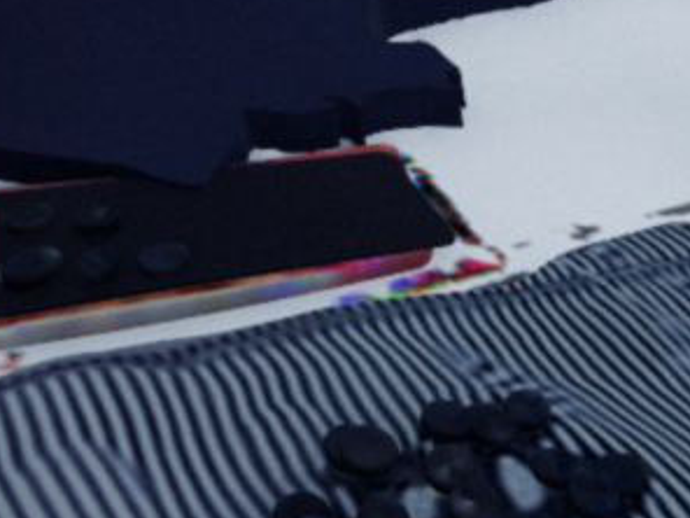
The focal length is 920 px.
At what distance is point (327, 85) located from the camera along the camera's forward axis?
38.9cm

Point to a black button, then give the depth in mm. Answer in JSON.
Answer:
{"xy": [541, 467], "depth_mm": 229}

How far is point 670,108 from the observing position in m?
0.43

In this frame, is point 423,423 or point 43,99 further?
point 43,99

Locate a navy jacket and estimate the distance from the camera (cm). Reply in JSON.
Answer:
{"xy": [301, 29], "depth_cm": 41.6}

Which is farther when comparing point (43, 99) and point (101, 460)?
point (43, 99)

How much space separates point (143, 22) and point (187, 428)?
8.36 inches

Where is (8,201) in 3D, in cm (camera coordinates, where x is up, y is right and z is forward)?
(1.9, -11.0, 32.7)

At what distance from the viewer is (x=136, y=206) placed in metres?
0.33

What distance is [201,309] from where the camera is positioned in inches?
11.72

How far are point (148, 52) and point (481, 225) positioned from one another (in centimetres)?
15.3

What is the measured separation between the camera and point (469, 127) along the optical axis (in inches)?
16.02

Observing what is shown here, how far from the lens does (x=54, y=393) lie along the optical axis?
0.25 m

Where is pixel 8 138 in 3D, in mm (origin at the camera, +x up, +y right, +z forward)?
(42, -116, 347)

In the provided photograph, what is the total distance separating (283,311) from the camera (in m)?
0.30

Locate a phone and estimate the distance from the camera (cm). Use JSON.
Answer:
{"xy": [308, 215], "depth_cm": 32.9}

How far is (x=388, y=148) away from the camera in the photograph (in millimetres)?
374

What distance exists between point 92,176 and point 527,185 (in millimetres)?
165

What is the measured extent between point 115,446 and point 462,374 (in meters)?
0.10
